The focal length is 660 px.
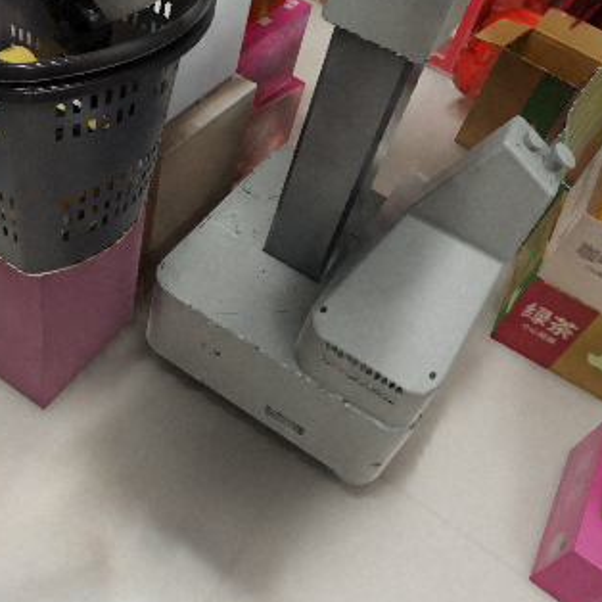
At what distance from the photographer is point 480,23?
2.187 meters

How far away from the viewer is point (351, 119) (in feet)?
3.132

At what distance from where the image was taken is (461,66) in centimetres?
216.1

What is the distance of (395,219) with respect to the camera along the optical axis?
105.1cm

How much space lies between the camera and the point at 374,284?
102.6 centimetres

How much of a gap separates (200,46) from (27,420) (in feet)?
2.348

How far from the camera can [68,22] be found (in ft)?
2.105

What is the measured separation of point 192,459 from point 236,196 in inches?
19.31

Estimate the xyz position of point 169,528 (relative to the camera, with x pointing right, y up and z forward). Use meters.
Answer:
(-0.219, -0.358, 1.145)

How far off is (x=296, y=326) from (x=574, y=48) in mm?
1308

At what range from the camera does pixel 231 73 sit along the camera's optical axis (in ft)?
4.082

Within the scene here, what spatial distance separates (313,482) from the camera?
125.9cm

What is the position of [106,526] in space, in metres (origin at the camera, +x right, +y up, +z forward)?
(-0.317, -0.351, 1.119)

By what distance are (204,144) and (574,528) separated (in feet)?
2.951

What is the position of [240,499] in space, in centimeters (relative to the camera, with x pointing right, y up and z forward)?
(-10.9, -32.8, 120.5)

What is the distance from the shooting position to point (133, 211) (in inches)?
36.64

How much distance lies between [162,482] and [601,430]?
80.8 centimetres
